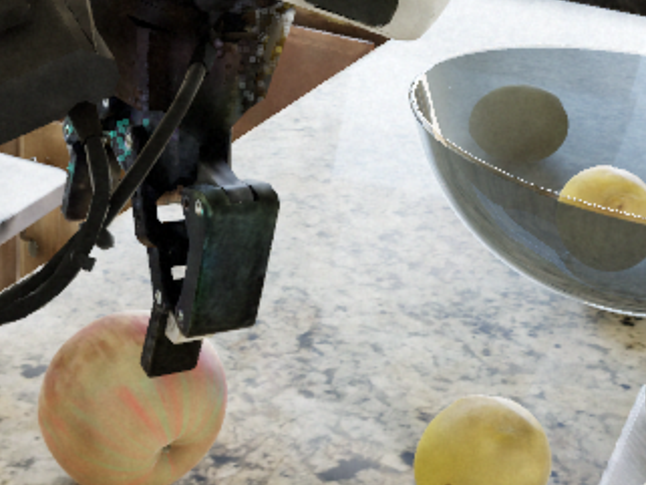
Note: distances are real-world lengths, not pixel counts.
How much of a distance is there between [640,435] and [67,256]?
1.210ft

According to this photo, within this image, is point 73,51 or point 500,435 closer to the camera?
point 73,51

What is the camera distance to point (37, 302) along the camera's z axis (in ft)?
1.322

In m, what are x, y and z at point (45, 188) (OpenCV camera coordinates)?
(-0.229, -0.045, 1.184)

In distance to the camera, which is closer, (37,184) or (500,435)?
(500,435)

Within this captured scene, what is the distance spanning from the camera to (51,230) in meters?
1.714

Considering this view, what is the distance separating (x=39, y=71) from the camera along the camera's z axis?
1.317ft

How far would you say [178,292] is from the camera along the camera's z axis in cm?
52.4

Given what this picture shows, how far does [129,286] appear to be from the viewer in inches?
32.43

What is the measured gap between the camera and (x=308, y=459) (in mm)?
681

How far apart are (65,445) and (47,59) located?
24.8 centimetres

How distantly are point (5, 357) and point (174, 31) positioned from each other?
31.9 centimetres

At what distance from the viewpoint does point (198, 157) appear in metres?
0.502

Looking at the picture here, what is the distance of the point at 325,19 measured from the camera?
1440 millimetres

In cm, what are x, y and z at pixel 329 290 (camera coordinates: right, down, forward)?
(0.3, 2.8, 84.3)

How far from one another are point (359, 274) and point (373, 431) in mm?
174

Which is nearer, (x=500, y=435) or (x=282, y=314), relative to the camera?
(x=500, y=435)
